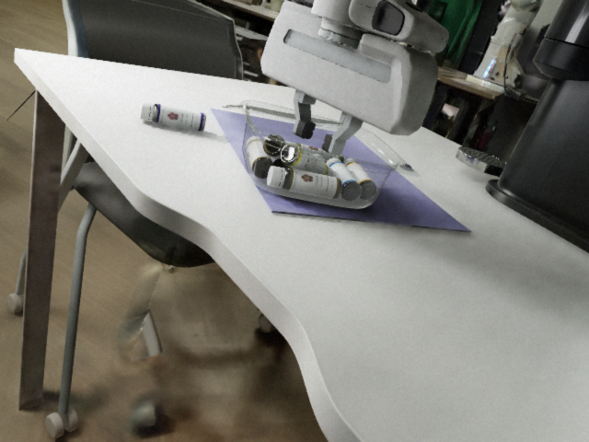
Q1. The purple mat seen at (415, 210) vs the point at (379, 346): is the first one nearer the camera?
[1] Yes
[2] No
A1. [2]

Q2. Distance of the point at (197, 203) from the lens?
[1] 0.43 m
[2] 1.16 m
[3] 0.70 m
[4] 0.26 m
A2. [1]

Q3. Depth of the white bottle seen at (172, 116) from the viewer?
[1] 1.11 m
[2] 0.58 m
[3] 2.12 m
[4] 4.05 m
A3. [2]

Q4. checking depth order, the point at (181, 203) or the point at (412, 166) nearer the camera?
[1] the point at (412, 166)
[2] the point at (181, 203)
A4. [2]

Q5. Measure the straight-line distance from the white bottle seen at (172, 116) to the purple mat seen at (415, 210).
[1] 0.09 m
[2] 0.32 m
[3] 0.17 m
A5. [2]

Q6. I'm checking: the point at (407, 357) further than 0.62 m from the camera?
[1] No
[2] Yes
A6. [1]

